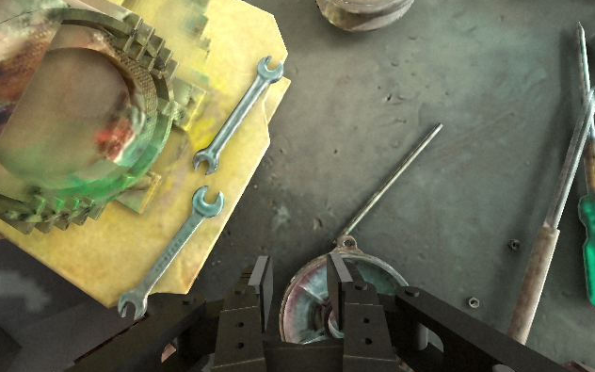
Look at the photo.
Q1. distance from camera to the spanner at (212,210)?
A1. 8.0 in

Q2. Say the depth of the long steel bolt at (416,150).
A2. 9.3 in

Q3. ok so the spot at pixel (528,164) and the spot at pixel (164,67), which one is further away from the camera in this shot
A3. the spot at pixel (528,164)

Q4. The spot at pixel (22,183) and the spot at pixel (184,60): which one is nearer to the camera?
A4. the spot at pixel (22,183)

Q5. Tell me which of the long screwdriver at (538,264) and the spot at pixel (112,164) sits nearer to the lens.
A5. the spot at pixel (112,164)

